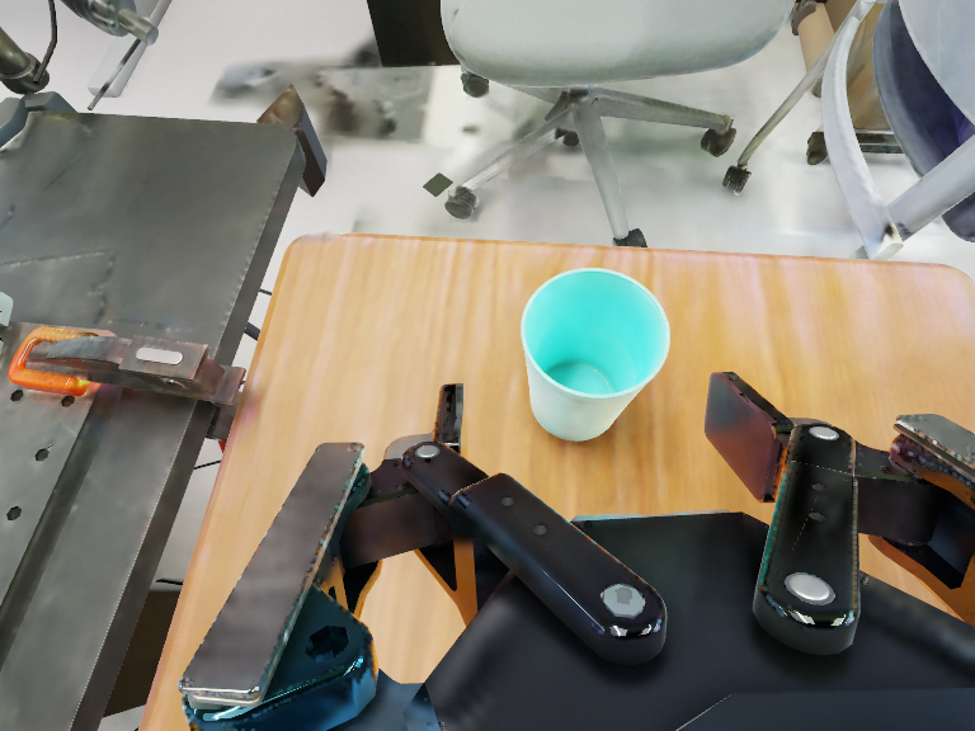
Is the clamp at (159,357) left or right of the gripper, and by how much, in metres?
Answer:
Just about 0.160 metres left.
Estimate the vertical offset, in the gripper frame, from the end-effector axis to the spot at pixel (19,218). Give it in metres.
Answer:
Move the gripper 0.037 metres up.
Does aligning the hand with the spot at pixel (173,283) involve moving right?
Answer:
No
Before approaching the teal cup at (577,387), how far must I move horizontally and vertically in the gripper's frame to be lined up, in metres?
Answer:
Move 0.011 metres right and 0.025 metres down.
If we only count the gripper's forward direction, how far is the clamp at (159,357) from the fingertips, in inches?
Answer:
Estimated 1.8 inches.
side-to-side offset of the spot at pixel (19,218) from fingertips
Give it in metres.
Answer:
Just about 0.299 metres left.
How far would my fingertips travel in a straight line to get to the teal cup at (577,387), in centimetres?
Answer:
About 6.7 centimetres.
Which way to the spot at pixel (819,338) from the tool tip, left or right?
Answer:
Should be right.
